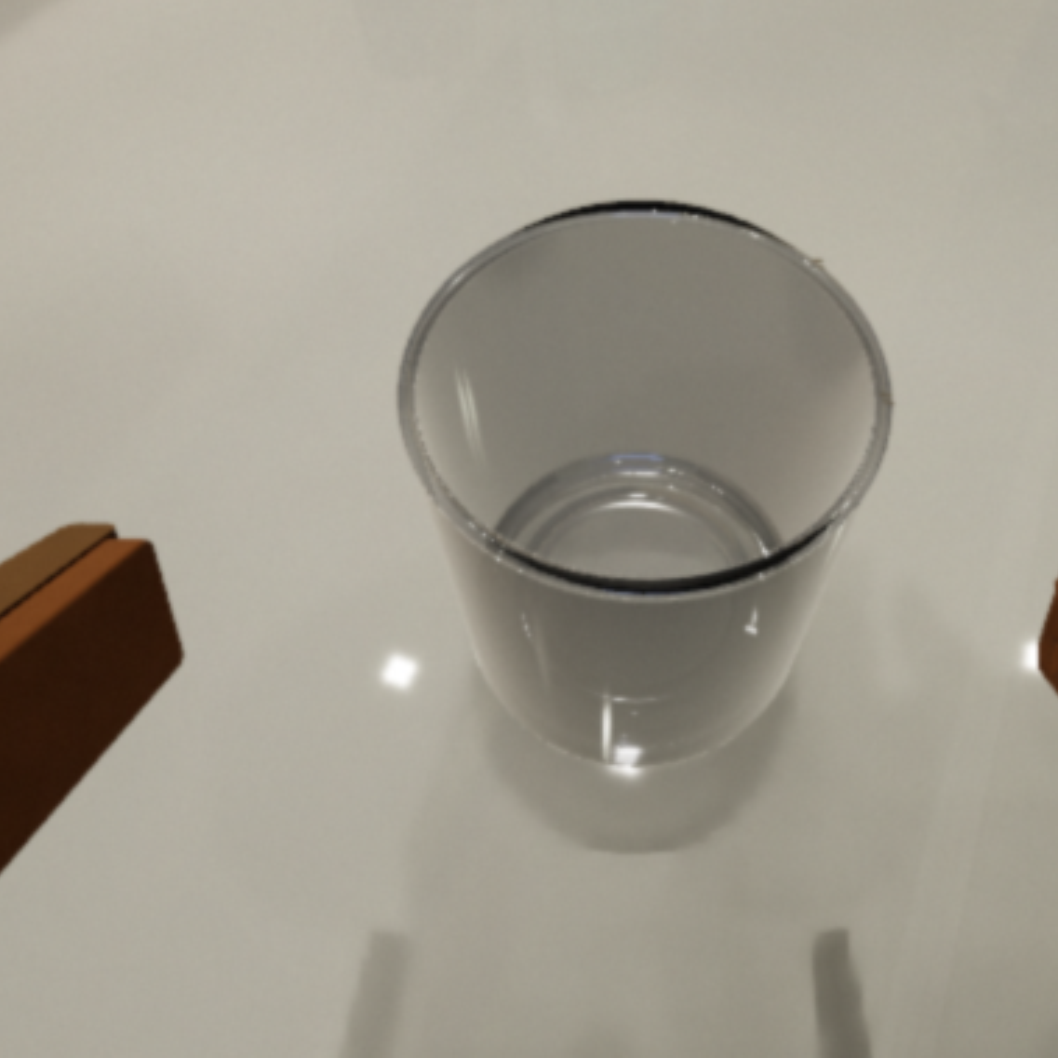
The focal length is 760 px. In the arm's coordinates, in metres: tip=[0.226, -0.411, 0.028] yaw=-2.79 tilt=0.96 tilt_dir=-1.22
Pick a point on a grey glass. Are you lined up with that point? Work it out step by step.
Grey glass: pixel (623, 607)
Going straight down, the gripper lands at: (615, 807)
Error right in the image ≈ 0.001 m
Error up in the image ≈ 0.010 m
Image right, in the arm's axes = (cos(yaw), sin(yaw)) = (cos(-2.79), sin(-2.79)) = (-0.939, -0.344)
Image up, in the arm's axes = (-sin(yaw), cos(yaw)) = (0.344, -0.939)
Move = error right × image right + error up × image up = 0.001 × (-0.939, -0.344) + 0.010 × (0.344, -0.939) = (0.003, -0.010) m
Target = tip + move = (0.226, -0.411) + (0.003, -0.010) = (0.229, -0.421) m
Distance to move = √(0.003² + (-0.010)²) = 0.010 m
Lined up (within 0.02 m)? 0.010 < 0.02, so yes
